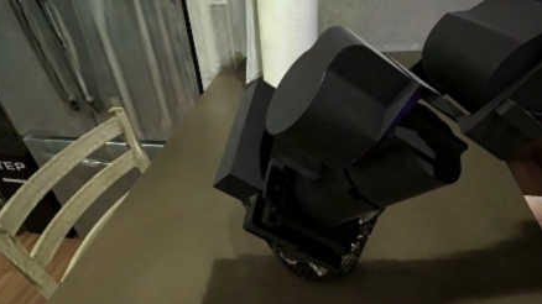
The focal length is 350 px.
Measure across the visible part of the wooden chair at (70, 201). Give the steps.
True span ≈ 41.1 cm
Edges: (9, 262), (137, 135)
Span in the image = √((137 − 9)² + (262 − 135)²) = 180 px
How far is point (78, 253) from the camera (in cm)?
78.1
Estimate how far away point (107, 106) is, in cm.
123.7
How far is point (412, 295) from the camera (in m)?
0.421
